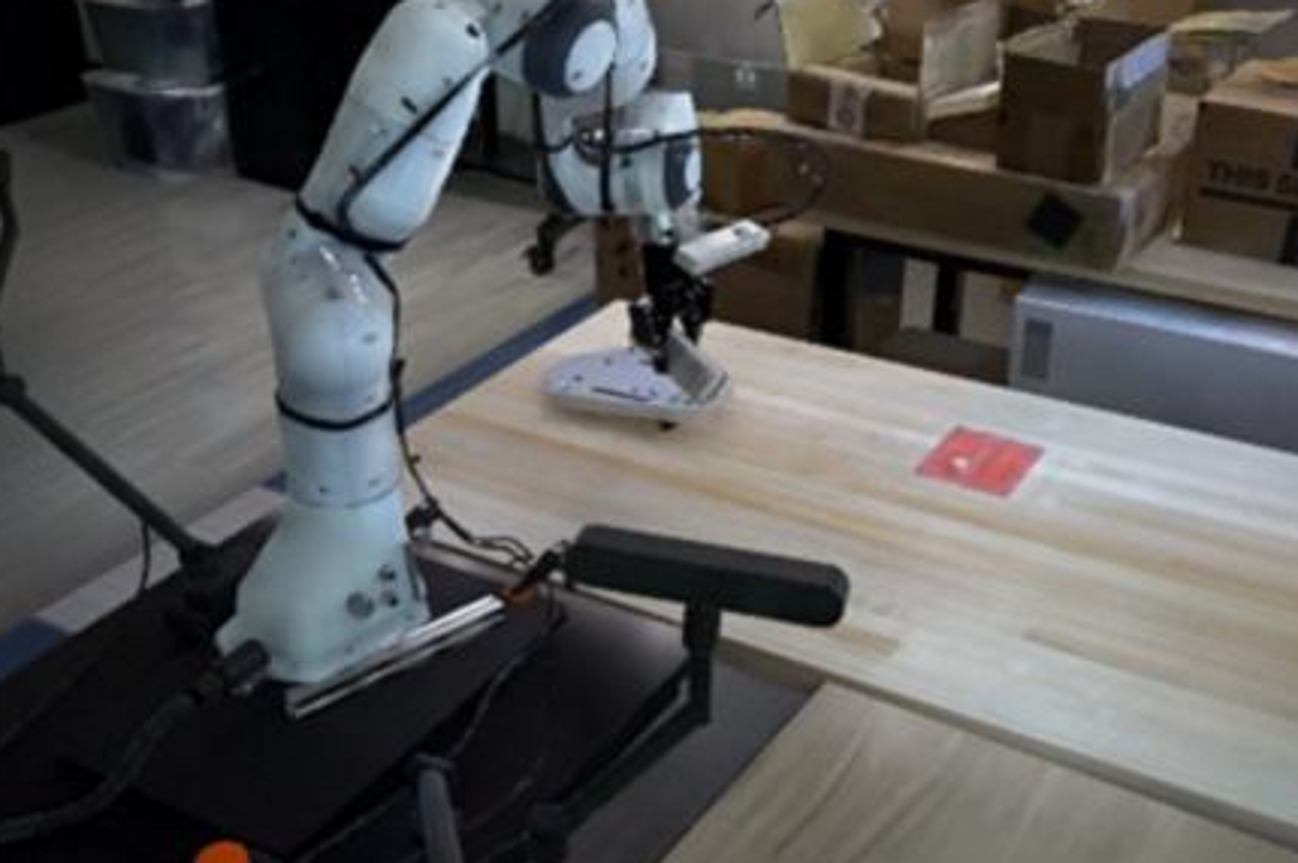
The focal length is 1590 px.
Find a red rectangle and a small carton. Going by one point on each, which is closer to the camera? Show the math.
Red rectangle: at (985, 448), depth: about 212.7 cm
Small carton: at (940, 49), depth: about 284.5 cm
Comparison: 212.7 < 284.5
Answer: red rectangle
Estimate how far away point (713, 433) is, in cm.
217.2
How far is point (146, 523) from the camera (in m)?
1.700
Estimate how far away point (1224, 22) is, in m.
3.209
